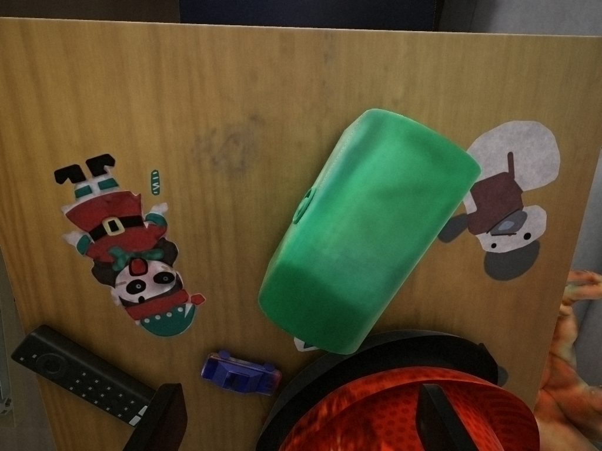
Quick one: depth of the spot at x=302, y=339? 16.0 centimeters
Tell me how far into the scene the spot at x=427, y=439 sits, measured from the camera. 9.2 centimeters
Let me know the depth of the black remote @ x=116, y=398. 24.0 centimeters
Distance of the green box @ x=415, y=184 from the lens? 14.0 centimeters
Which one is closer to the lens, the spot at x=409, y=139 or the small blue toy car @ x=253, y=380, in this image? the spot at x=409, y=139
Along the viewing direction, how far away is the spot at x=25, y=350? 22.2 centimeters
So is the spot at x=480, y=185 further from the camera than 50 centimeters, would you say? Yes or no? no
